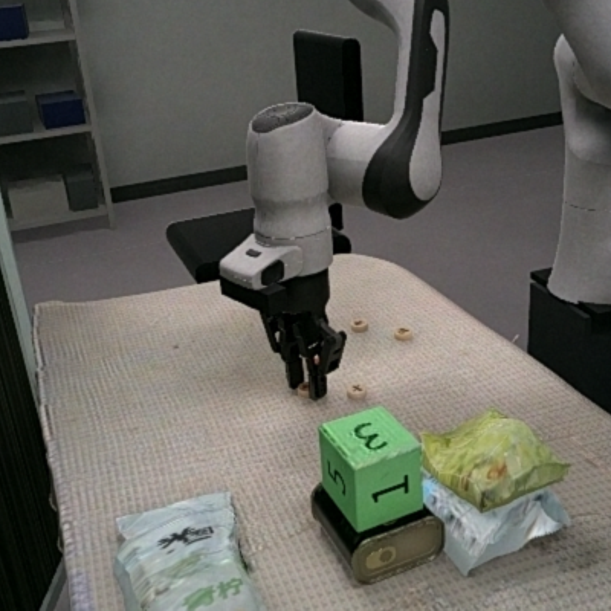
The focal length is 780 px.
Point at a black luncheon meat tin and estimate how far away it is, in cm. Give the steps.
Location: (364, 553)
Edges: (324, 529), (439, 553)
Apparent size = sqrt((439 - 324)^2 + (553 - 529)^2) = 117 px
True size: about 10.5 cm
Depth = focal length * true size / apparent size = 780 * 10.5 / 117 = 70.0 cm
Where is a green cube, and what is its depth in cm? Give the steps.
Location: (368, 480)
Edges: (354, 414), (390, 520)
Apparent size = sqrt((390 - 354)^2 + (520 - 414)^2) = 112 px
True size: about 9.7 cm
Depth = focal length * true size / apparent size = 780 * 9.7 / 112 = 67.6 cm
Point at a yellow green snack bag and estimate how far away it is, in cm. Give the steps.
Location: (512, 462)
Edges: (435, 478), (541, 440)
Apparent size = sqrt((541 - 435)^2 + (478 - 440)^2) = 113 px
True size: about 10.4 cm
Depth = focal length * true size / apparent size = 780 * 10.4 / 113 = 71.8 cm
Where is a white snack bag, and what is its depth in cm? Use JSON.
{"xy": [536, 520], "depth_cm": 70.0}
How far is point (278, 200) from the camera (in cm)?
82.8
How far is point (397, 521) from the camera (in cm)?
67.7
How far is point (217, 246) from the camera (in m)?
2.117
